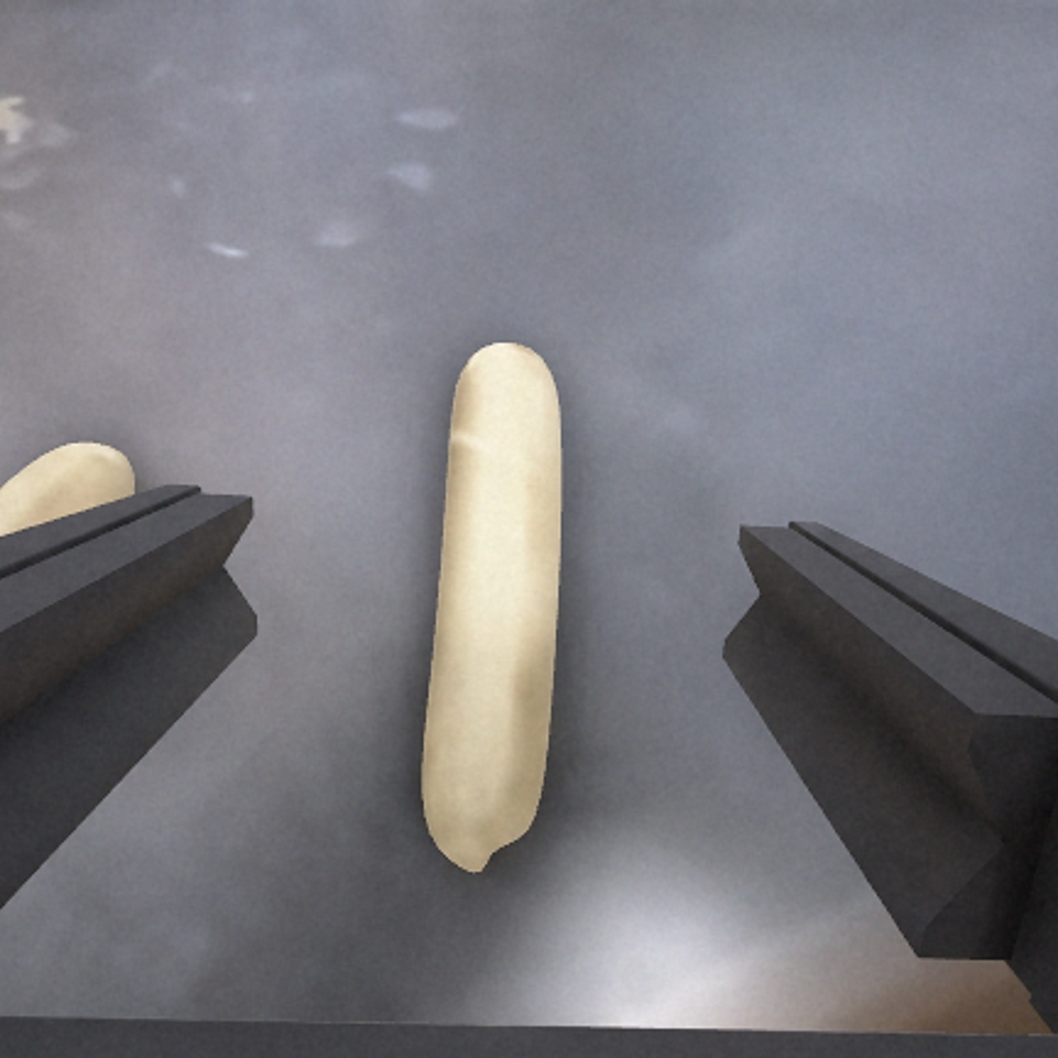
1. the cream dough roll at pixel (476,760) how wide
25 mm
2. Give the true size of the cream dough roll at pixel (476,760) along its longest axis.
111 mm
